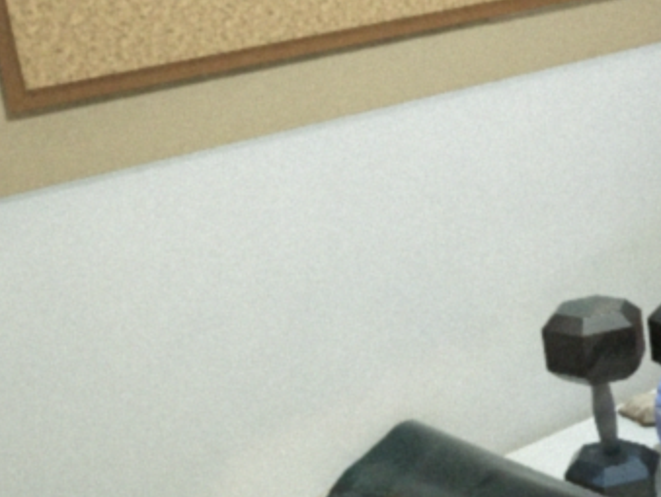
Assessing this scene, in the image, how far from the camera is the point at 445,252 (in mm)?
1874

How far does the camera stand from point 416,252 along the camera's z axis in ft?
6.05

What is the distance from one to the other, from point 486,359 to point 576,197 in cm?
33.2

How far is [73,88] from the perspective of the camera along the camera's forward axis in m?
1.52

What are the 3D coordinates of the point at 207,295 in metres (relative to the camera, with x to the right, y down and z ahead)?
(-0.179, 0.068, 1.666)

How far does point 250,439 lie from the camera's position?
172.8 centimetres

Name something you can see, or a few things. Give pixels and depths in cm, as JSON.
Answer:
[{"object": "black dumbbell", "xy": [630, 476], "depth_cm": 163.0}]

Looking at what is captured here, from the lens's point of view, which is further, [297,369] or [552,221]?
[552,221]

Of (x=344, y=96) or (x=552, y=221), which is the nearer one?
(x=344, y=96)

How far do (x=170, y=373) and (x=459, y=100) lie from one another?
644 millimetres

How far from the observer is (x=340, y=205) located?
1.76m

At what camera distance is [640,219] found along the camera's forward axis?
2.09 meters

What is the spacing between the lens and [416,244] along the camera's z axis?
1.84 m

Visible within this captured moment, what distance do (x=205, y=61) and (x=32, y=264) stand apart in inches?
14.67

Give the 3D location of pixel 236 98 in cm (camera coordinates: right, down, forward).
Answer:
(-13.6, -21.8, 165.2)

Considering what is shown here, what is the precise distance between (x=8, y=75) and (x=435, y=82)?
0.68 m

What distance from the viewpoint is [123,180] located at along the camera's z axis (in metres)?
1.58
